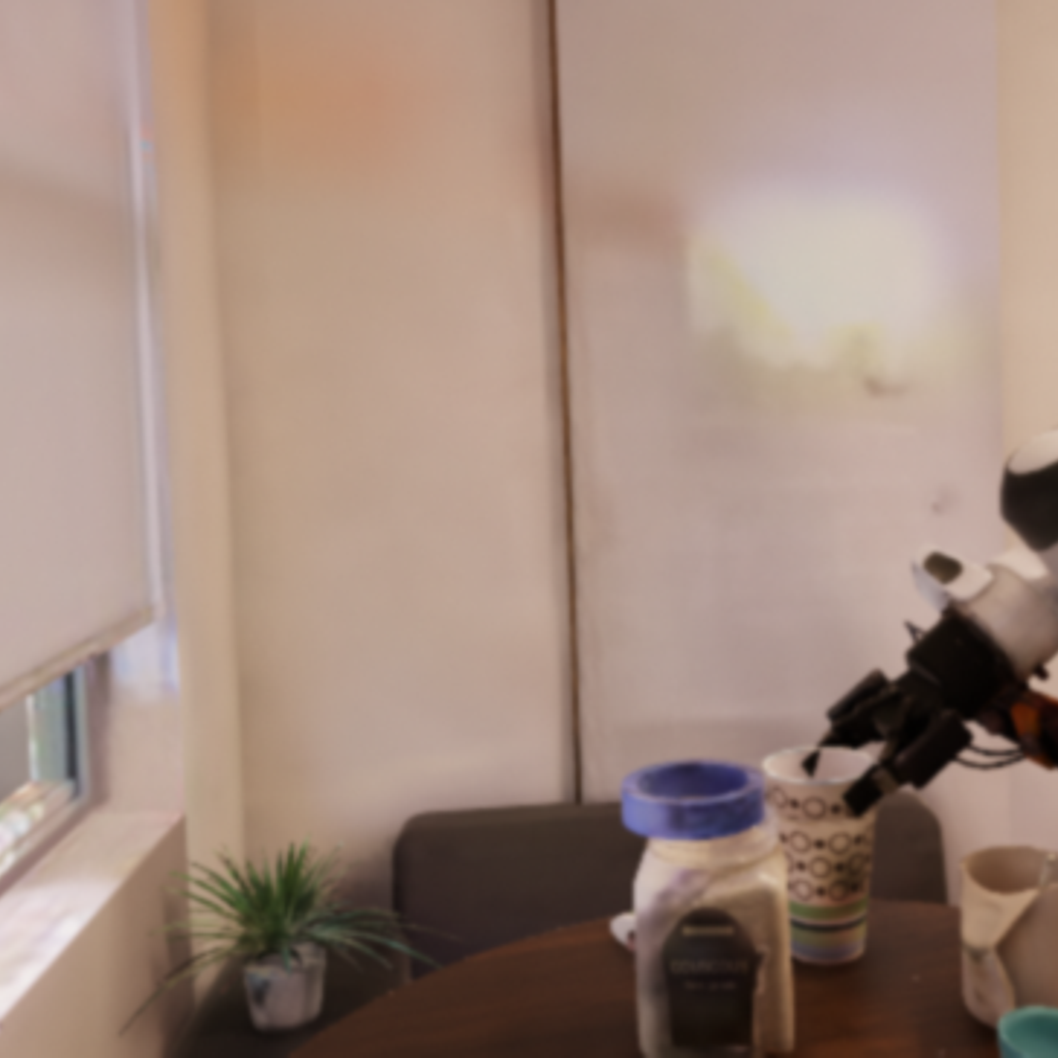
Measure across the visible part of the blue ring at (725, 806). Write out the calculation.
True size ≈ 9.4 cm
Edges: (622, 799), (763, 799)
Size in the image = 763 - 622 = 141 px
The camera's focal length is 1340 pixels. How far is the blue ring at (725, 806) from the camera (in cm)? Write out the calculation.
Depth = focal length * true size / size in the image = 1340 * 9.4 / 141 = 89.3 cm
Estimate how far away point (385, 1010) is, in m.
0.97
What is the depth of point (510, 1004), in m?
0.97
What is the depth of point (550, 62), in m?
2.36
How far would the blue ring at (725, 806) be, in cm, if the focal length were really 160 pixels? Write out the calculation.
Depth = focal length * true size / size in the image = 160 * 9.4 / 141 = 10.7 cm
